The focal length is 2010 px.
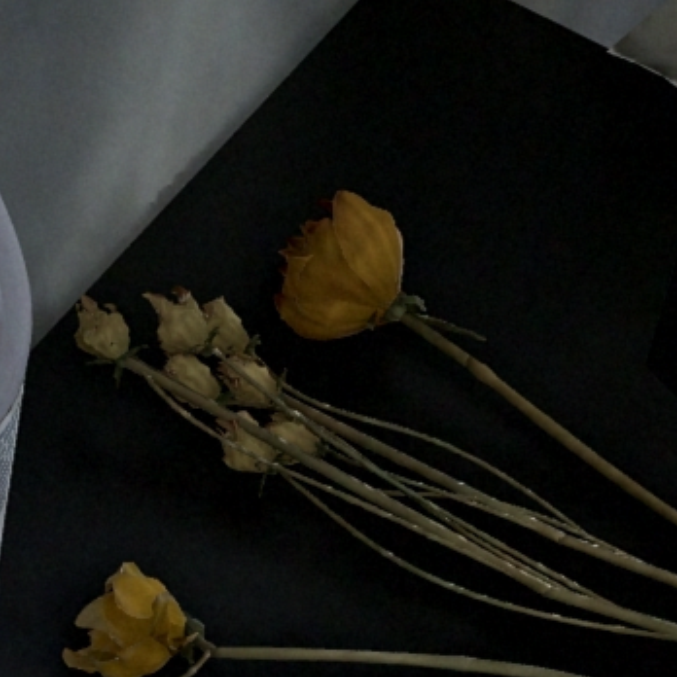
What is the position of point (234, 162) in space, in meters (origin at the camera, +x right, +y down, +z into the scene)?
(-0.031, -0.053, 0.611)

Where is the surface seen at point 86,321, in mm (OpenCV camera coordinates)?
(-64, -4, 513)

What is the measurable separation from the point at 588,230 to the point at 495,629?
0.537 feet

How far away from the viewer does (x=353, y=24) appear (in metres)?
0.673

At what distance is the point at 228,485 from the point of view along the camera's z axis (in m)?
0.522

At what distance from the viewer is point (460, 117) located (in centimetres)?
65.0

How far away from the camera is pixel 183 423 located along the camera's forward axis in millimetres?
534

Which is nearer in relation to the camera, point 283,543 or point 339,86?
point 283,543

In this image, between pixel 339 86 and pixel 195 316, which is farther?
pixel 339 86

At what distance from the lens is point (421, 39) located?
67.5 cm

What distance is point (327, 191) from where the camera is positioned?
611mm

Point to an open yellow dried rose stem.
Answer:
(139, 602)

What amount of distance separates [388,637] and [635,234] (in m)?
0.187

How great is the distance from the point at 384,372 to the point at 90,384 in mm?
83

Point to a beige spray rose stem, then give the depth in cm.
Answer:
(193, 333), 51.1 cm

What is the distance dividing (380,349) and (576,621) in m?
0.108

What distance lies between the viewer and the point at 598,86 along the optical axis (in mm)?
678

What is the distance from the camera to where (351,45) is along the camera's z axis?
2.179ft
